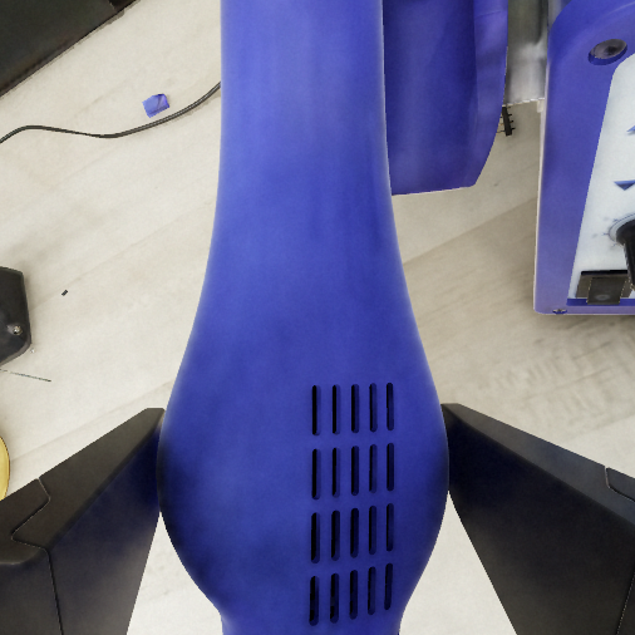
Operator: The spot at pixel (40, 68) is how far from the camera? Tell me briefly.
Robot: Looks like 0.396 m.
Operator: Pick the nearer of the spot at pixel (301, 261) and the spot at pixel (186, 142). Tell me briefly.
Robot: The spot at pixel (301, 261), it seems.
Operator: Roughly how far is the spot at pixel (40, 68) from the blue hot air gun seen at (276, 368) in the actual scene? Tell me briefly.
Robot: It comes to 0.434 m.
Operator: Quick sanity check: the spot at pixel (408, 380) more than 0.04 m out from the camera? Return a boolean.
Robot: True
Operator: Is the blue hot air gun seen at (276, 368) nearer than 0.1 m to the camera or not? Return a boolean.
Robot: True
Operator: What is the distance between the spot at pixel (186, 142) and the spot at pixel (362, 407), measured point to point? Tell me briefly.
Robot: Approximately 0.272 m.
